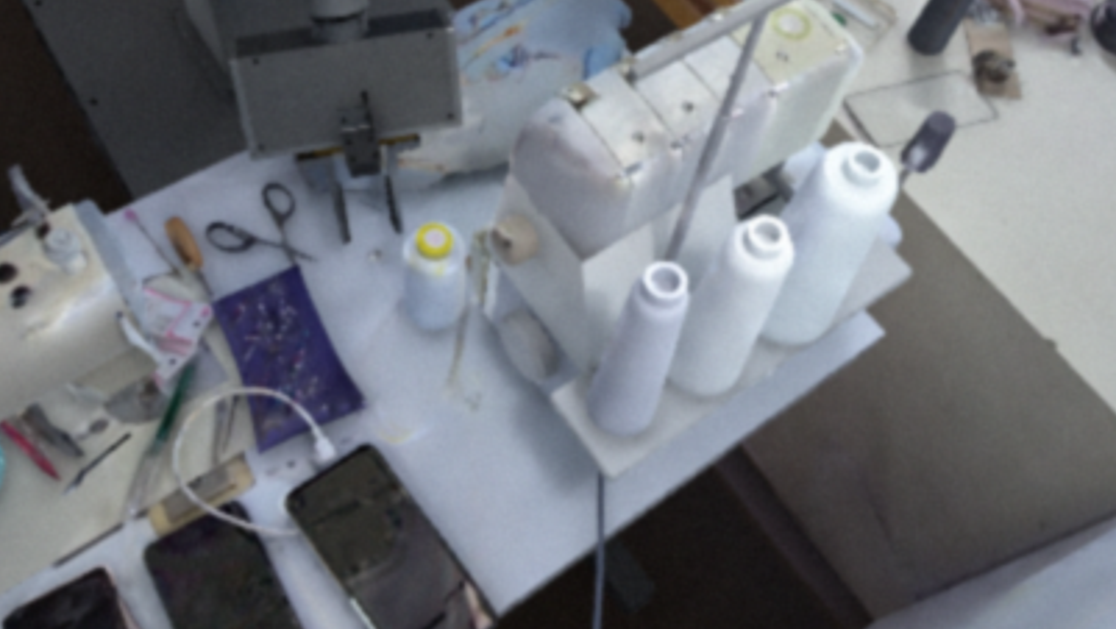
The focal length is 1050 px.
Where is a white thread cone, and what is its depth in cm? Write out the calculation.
Pixel: (727, 299)
Edge pixels: (695, 288), (764, 321)
Size in pixels = √((764 - 695)² + (321 - 288)²) = 76 px
Physical size ≈ 4.5 cm
Distance from the camera = focal length × physical size / size in pixels = 1050 × 4.5 / 76 = 62.2 cm
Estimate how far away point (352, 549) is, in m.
0.750
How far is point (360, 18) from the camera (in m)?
0.761
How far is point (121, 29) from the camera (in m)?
1.445
